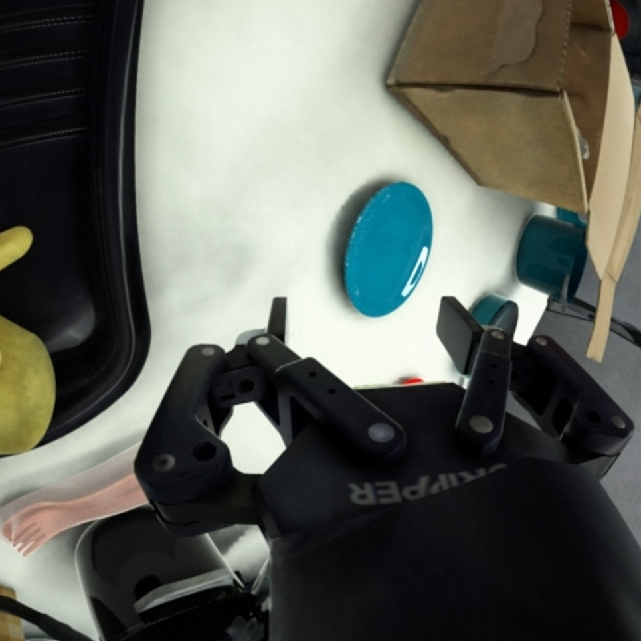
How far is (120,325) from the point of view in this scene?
0.126 metres

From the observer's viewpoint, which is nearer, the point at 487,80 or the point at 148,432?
the point at 148,432

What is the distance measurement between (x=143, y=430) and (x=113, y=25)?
0.650 feet

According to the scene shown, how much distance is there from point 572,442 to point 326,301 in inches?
6.82

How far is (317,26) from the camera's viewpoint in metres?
0.146

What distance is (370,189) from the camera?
0.217m

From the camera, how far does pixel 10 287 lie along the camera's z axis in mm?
108

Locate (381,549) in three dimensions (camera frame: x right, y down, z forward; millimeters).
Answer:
(8, 29, 38)

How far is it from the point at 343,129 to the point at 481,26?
109mm

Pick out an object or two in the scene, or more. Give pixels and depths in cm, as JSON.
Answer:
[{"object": "brown cardboard box", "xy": [537, 86], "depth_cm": 11.9}, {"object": "teal plate", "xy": [380, 246], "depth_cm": 23.4}, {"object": "teal pot", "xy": [553, 270], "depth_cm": 36.9}]

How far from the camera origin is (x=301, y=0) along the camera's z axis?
13.4 centimetres

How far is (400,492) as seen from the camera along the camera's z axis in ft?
0.220

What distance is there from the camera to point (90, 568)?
0.466ft

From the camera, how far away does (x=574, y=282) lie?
0.425 metres

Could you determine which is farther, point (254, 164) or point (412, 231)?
point (412, 231)

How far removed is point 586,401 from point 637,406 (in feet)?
2.899

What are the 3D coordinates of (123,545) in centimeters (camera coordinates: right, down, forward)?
(-11.6, 13.3, 15.5)

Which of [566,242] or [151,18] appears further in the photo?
[566,242]
